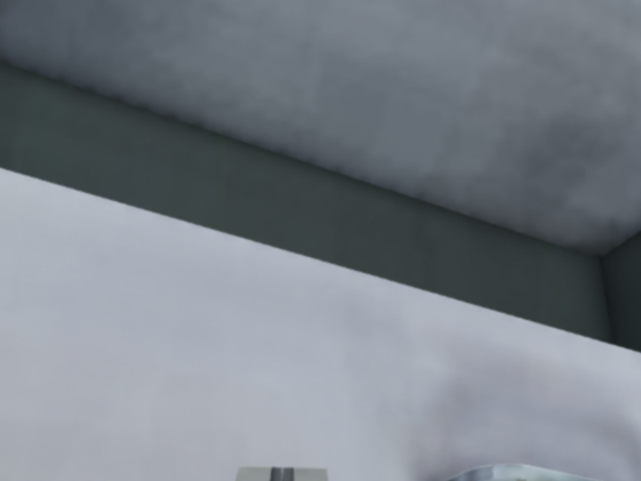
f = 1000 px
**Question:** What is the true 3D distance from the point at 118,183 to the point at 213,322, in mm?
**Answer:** 284 millimeters

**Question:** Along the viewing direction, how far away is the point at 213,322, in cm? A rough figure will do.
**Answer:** 28 centimeters

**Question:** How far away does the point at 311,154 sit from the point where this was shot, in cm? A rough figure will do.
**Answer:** 61 centimeters

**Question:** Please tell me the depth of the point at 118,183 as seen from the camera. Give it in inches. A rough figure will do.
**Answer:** 21 inches

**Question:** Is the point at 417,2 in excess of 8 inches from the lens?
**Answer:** yes

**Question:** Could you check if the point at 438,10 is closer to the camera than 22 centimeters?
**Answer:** no

